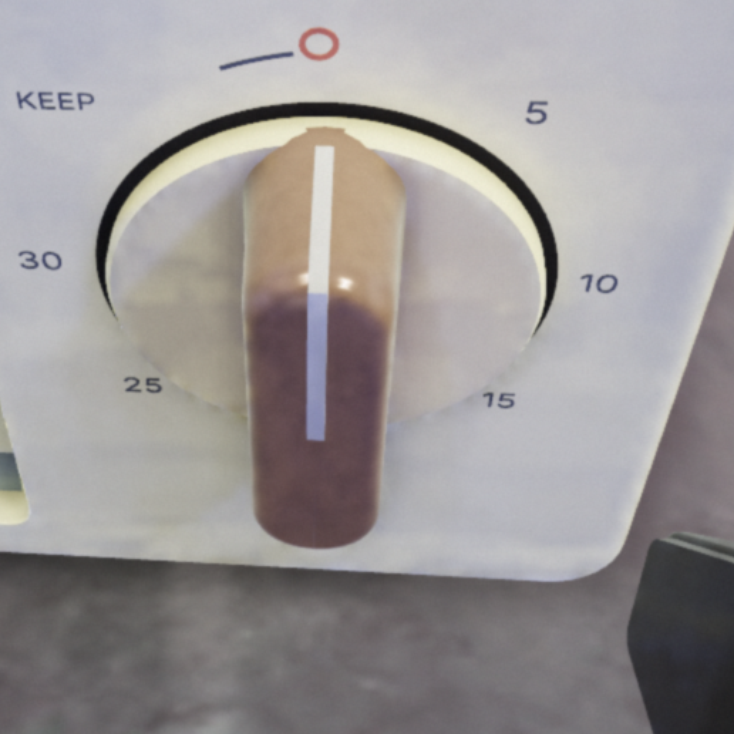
What is the depth value of pixel (556, 618)? Give it in cm. Leave out the unit. 17.5
What is the depth value of pixel (714, 359)? Give it in cm. Leave out the unit. 20.4
What is the depth value of pixel (498, 158)? Give it in cm. Leave out the unit. 9.7
What is the depth value of pixel (330, 184)? Give it in cm. Leave out the unit. 8.9
What is the depth value of pixel (417, 221)? Give it in cm. Leave out the unit. 10.0
What is the depth value of pixel (14, 507)? Give it in cm. Leave out the unit. 14.2
Say the depth of pixel (438, 686). Give it in cm. Leave out the unit. 16.9
Please determine how far apart pixel (498, 158) and pixel (330, 184) are. Give it in cm. Leave out the unit. 1.5
